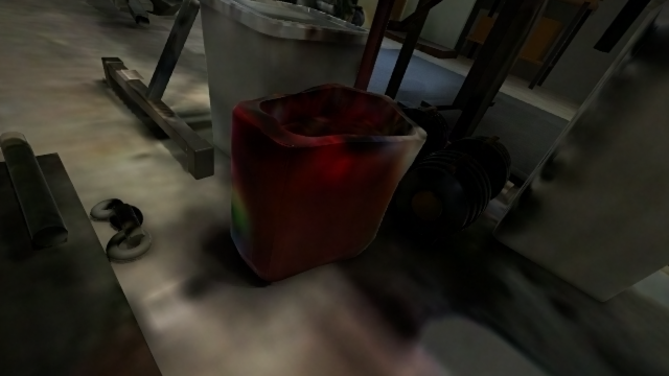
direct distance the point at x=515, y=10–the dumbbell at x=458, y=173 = 40.5 inches
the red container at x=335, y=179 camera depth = 16.0 inches
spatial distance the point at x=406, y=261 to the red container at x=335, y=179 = 13.8 inches
